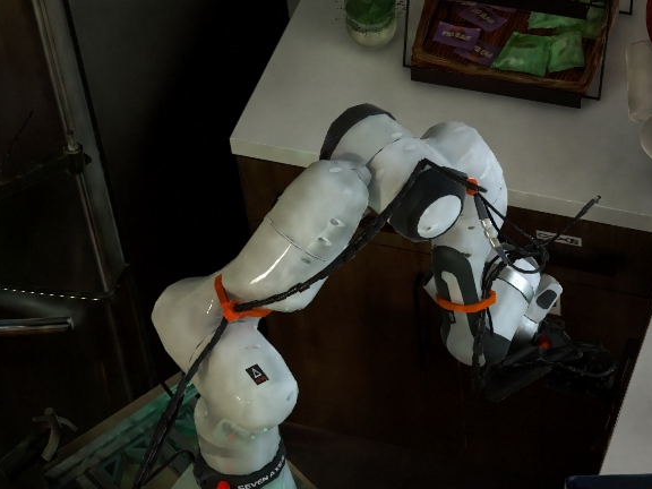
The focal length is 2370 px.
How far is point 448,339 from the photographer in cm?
335.0

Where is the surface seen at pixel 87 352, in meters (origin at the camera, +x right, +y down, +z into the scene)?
(-0.397, 0.180, 3.947)

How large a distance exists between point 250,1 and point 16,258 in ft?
2.29

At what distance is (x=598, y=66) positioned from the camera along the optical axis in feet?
12.63

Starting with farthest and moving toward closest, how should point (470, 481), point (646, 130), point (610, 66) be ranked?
point (470, 481)
point (610, 66)
point (646, 130)

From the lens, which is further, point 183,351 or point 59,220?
point 59,220

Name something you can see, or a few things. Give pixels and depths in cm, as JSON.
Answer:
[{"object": "green snack bag", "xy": [518, 53], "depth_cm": 380.6}]

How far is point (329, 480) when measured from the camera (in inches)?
173.75

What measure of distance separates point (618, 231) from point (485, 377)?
0.38m

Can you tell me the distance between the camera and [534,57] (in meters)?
3.80

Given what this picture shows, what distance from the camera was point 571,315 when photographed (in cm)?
387.0

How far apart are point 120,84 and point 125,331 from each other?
455 millimetres

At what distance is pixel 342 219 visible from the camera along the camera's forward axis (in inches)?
118.07

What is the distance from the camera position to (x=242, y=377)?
118.84 inches

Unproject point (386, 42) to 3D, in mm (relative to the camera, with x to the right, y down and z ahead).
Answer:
(100, -334, 3913)

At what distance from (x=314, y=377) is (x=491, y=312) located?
95.3cm

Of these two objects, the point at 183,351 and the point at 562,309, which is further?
the point at 562,309

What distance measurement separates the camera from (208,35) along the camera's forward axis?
13.172 ft
